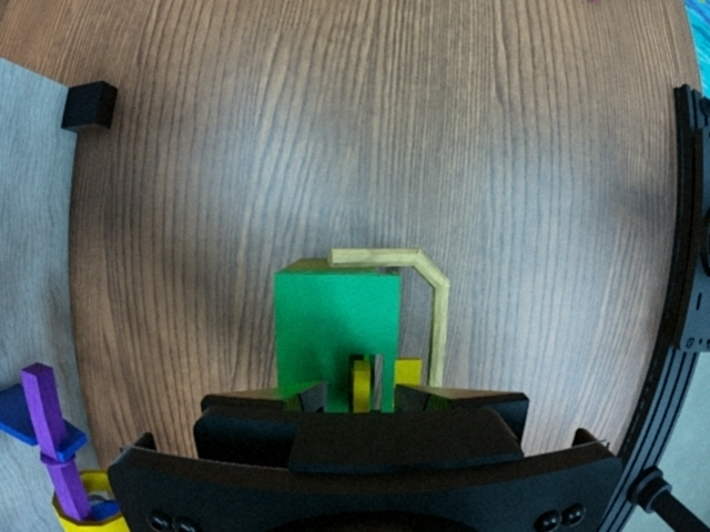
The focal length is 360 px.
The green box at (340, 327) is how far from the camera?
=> 16.5 cm
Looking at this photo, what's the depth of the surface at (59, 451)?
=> 12.5 cm
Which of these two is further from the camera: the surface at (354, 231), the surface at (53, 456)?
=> the surface at (354, 231)
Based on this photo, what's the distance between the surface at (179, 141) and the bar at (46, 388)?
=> 18.4 cm
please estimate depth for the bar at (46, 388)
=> 12.8 cm
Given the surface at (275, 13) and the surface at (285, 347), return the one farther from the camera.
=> the surface at (275, 13)
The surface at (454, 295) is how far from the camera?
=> 23.9 cm
